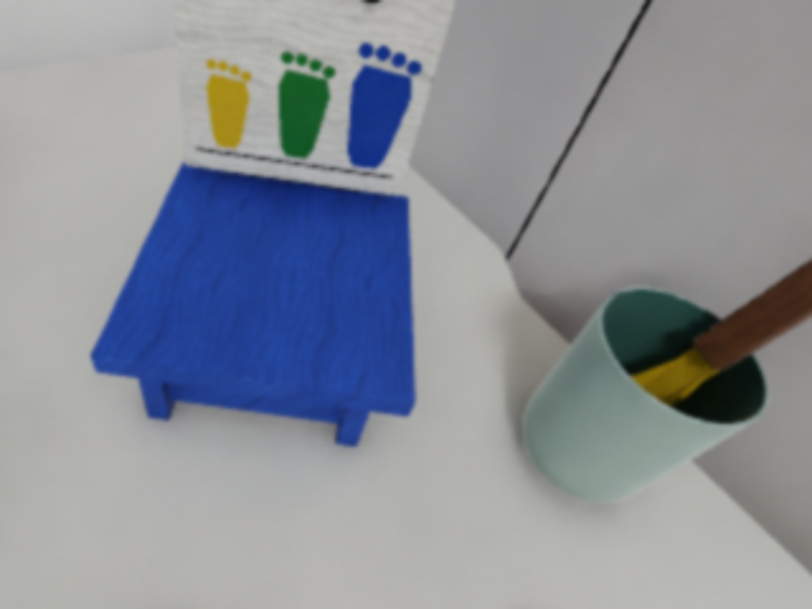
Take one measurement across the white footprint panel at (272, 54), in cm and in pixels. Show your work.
True span ≈ 12.9 cm
Edges: (177, 38), (431, 81)
Span in the image = √((431 - 177)² + (81 - 38)²) = 258 px
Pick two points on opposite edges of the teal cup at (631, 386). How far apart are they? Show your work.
True span ≈ 7.3 cm
Edges: (590, 319), (679, 466)
Span in the image = √((679 - 590)² + (466 - 319)²) = 172 px
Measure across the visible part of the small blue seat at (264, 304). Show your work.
True span ≈ 15.0 cm
Edges: (124, 284), (413, 327)
Span in the image = √((413 - 124)² + (327 - 284)²) = 292 px
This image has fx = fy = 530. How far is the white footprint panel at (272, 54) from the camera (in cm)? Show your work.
Depth = focal length · true span / span in the image = 530 · 12.9 / 258 = 26.5 cm
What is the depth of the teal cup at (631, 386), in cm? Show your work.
Depth = focal length · true span / span in the image = 530 · 7.3 / 172 = 22.5 cm
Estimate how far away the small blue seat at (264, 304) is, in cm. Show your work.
Depth = focal length · true span / span in the image = 530 · 15.0 / 292 = 27.2 cm
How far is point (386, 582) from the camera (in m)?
0.25
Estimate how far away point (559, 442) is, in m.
0.26
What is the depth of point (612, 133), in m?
0.32
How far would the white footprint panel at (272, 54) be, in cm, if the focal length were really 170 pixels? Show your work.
Depth = focal length · true span / span in the image = 170 · 12.9 / 258 = 8.5 cm
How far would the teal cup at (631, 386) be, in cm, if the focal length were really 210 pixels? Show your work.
Depth = focal length · true span / span in the image = 210 · 7.3 / 172 = 8.9 cm
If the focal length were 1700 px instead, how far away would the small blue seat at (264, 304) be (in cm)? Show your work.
Depth = focal length · true span / span in the image = 1700 · 15.0 / 292 = 87.3 cm
